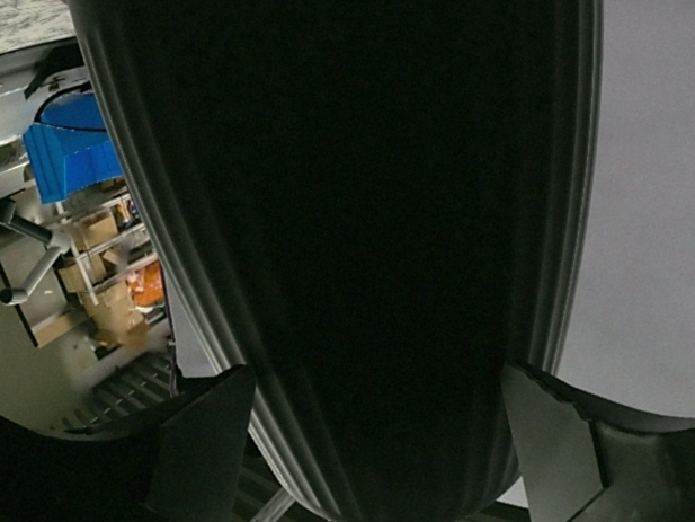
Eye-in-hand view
* **excess range of the point at [496, 454] relative to the point at [240, 311]:** 0.04 m
* **closest to lens, the point at [630, 389] or the point at [446, 271]:** the point at [446, 271]
* **excess range of the point at [229, 311] relative to the point at [265, 91]:** 0.05 m
* **range to the point at [589, 442]:** 0.08 m
* **Euclidean the point at [589, 442]–the point at [446, 271]:** 0.06 m
